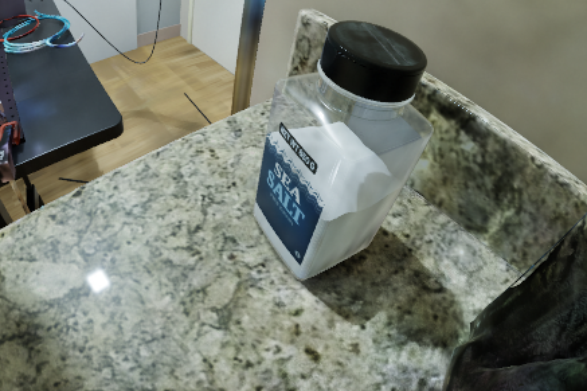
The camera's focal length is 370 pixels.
How far is the bottle at pixel x=331, y=129 from me, looking through this camera? Reply in plain English. Answer: 7.1 inches from the camera.
Quick one: is the bottle at pixel x=331, y=129 under 7.4 inches wide? Answer: yes
